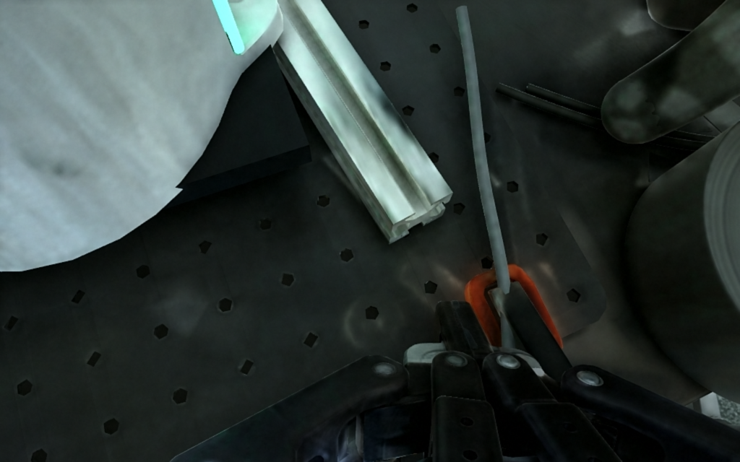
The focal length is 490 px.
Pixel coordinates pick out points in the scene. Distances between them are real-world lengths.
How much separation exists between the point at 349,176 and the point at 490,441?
5.17 inches

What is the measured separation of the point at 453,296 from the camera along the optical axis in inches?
7.55

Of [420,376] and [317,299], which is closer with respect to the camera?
[420,376]

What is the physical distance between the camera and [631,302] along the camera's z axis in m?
0.20

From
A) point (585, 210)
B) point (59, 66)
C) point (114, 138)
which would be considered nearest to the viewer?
point (59, 66)

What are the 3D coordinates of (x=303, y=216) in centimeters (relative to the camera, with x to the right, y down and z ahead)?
(-2.7, -0.6, 20.1)

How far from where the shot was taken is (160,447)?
0.17m

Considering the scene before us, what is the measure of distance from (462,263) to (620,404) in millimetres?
94

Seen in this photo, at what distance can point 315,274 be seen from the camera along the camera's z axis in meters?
0.19

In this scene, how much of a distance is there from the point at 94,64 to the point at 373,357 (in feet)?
0.34

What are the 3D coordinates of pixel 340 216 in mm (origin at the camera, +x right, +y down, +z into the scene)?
(-12, -6, 201)

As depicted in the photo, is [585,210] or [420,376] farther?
[585,210]

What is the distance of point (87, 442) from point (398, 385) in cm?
12.9

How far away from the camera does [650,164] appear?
22.5cm

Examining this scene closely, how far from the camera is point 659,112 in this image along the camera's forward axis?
0.656ft

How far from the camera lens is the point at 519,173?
0.686 feet

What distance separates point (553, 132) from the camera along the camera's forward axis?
0.23 metres
